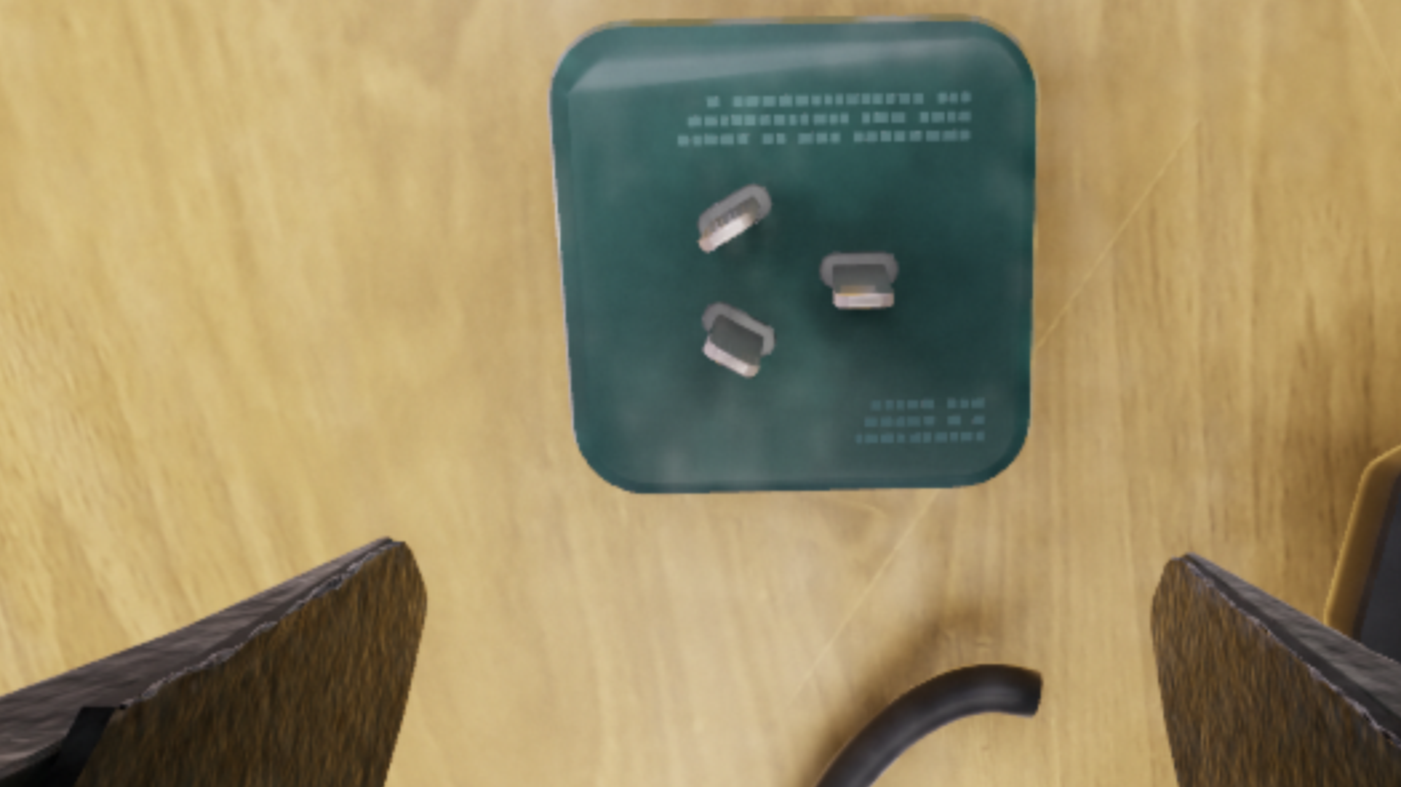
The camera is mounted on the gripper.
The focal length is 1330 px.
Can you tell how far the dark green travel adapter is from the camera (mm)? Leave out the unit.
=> 152
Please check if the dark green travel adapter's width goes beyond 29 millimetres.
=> yes
